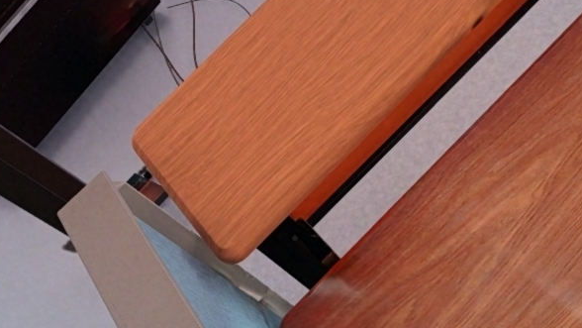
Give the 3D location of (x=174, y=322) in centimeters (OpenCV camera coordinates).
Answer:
(-8.5, 11.6, 61.6)

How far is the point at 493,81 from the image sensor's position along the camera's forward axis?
1612 millimetres

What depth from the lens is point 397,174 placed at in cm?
161.6

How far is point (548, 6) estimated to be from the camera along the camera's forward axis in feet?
5.359

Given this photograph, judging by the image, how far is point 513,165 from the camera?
0.794 metres

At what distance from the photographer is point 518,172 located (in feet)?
2.587

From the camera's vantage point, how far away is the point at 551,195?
0.761 meters

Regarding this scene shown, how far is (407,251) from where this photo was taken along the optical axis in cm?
80.6

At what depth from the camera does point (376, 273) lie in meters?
0.811

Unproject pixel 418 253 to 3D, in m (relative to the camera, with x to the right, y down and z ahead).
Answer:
(0.124, 0.086, 0.799)

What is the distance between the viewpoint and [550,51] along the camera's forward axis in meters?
0.835

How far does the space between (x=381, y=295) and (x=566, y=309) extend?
175 mm

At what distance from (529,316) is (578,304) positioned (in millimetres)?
43

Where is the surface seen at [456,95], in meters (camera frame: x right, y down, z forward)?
(0.334, -0.138, 1.638)
